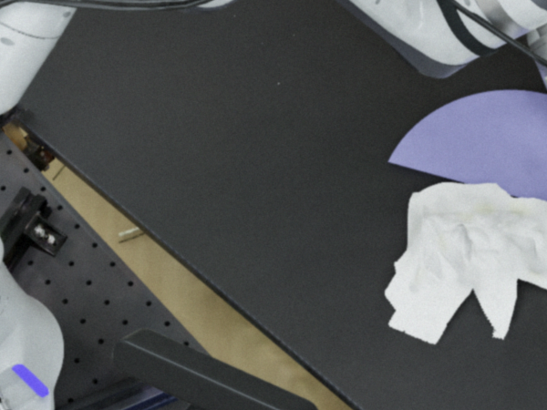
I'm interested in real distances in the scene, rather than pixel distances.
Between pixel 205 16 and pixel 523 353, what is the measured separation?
0.524 metres

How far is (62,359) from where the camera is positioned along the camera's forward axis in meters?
1.856

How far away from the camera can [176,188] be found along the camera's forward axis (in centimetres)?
200.2

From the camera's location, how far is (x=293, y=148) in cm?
200.5

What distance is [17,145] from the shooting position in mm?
2091

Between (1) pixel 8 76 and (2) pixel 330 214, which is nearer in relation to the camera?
(1) pixel 8 76

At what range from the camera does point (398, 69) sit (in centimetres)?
203.2

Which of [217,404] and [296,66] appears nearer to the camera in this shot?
[217,404]

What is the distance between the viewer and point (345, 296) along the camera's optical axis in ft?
6.284

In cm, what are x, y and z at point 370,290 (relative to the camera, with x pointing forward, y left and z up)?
(191.5, -9.6, -8.4)

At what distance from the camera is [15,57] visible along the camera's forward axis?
148.6cm

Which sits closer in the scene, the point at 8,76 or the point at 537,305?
the point at 8,76

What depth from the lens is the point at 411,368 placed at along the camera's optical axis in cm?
186.8

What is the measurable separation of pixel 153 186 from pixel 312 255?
188 mm

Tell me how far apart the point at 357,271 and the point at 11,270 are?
0.348 metres

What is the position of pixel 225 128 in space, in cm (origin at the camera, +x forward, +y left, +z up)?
(202.7, 5.0, 7.9)

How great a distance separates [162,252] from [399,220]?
0.907 metres
